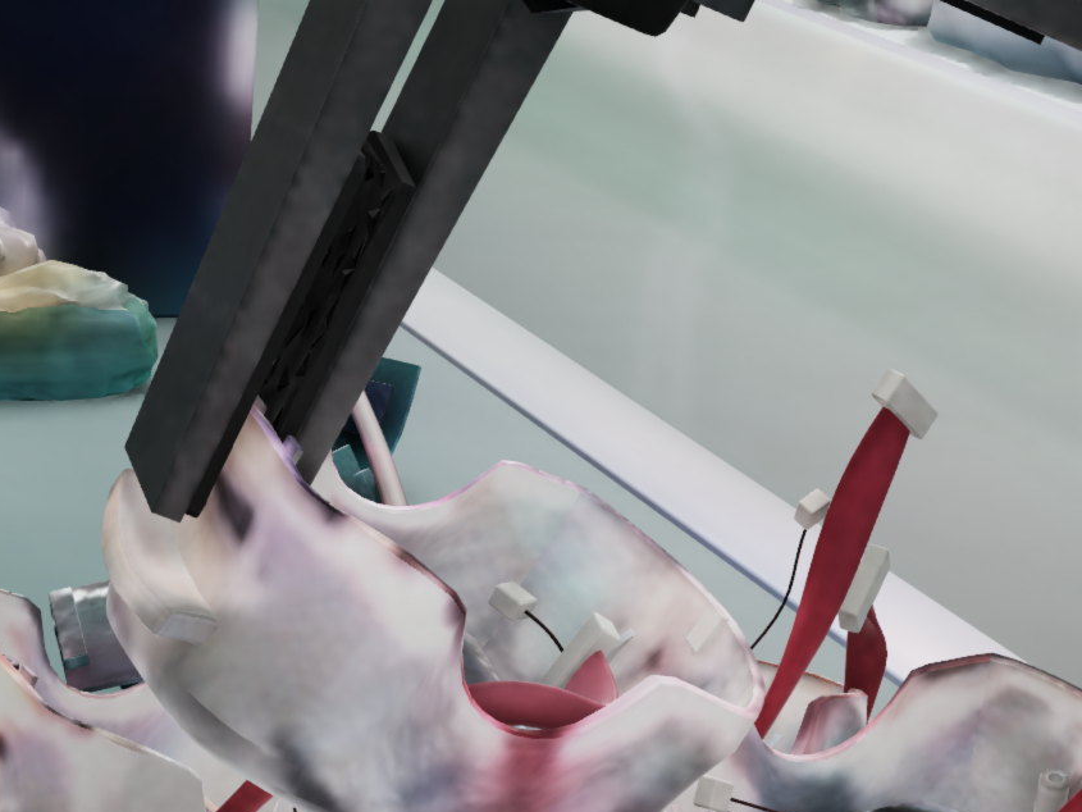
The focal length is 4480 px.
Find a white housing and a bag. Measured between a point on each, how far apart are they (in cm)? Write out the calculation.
White housing: pixel (551, 617), depth ≈ 63.7 cm
Bag: pixel (55, 329), depth ≈ 139.8 cm
Gap in the image plane ≈ 15.0 cm
Depth gap = 139.8 - 63.7 = 76.1 cm
Straight-line distance = √(gap in the image plane² + depth gap²) = √(15.0² + 76.1²) = 77.6 cm
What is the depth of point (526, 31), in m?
0.559
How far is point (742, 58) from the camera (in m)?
2.244
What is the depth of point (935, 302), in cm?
163.9
